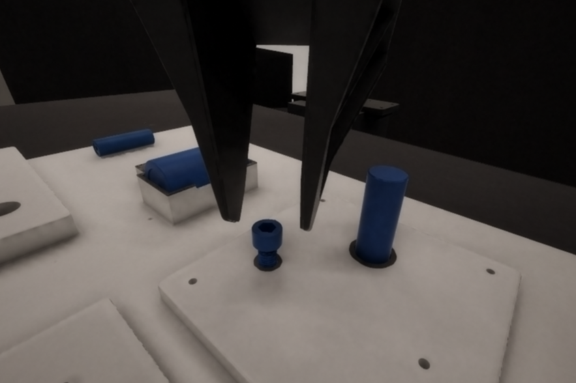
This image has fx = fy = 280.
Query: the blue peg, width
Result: around 0.6 inches
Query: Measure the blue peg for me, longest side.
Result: around 1.7 inches
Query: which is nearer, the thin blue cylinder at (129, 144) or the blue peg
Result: the blue peg
